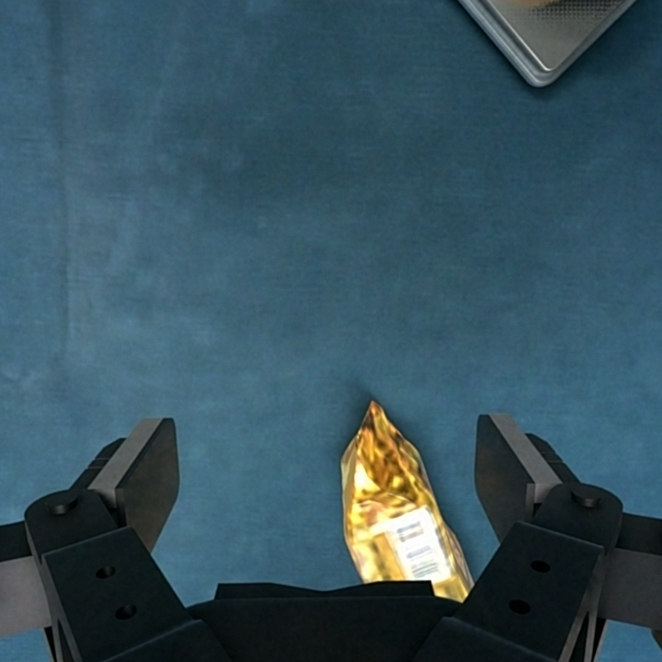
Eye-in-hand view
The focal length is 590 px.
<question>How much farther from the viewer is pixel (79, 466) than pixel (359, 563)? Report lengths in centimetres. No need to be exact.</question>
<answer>5</answer>
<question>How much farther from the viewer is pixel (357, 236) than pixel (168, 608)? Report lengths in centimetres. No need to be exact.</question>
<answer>22</answer>
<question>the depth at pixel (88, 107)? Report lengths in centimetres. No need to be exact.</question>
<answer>27</answer>
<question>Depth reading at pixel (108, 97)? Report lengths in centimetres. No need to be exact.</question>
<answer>27</answer>
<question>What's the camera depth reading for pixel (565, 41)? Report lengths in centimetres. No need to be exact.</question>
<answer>25</answer>
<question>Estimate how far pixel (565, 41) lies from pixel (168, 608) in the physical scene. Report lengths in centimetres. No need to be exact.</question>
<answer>27</answer>
